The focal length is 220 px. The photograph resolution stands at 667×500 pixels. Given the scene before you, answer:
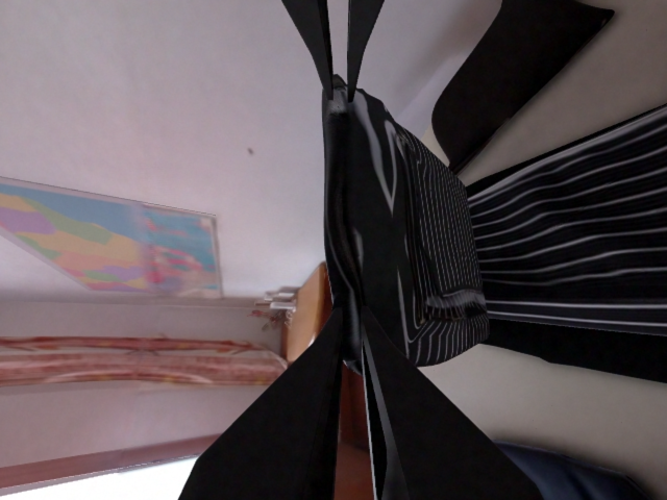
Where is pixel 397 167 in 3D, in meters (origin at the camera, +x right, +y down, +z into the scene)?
(0.042, -0.054, 0.143)

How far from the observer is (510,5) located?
1.033ft

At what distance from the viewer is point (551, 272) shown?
0.724ft

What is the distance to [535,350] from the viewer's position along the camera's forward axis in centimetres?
24.4

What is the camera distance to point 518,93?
0.943ft

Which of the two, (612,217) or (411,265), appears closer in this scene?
(411,265)

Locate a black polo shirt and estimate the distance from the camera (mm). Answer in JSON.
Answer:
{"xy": [593, 348], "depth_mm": 206}

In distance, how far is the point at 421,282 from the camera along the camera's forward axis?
5.40 inches

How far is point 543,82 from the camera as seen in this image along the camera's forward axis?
0.271 m

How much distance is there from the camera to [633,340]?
0.186 meters

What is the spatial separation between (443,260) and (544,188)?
16.7 cm

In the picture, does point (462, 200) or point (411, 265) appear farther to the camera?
point (462, 200)

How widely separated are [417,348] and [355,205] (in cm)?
8.4

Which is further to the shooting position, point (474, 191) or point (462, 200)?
point (474, 191)

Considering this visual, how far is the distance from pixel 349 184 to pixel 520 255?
0.241 m

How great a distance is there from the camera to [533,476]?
228mm

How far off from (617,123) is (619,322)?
190 mm

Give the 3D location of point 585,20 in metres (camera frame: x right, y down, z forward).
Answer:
(0.272, -0.249, 0.237)
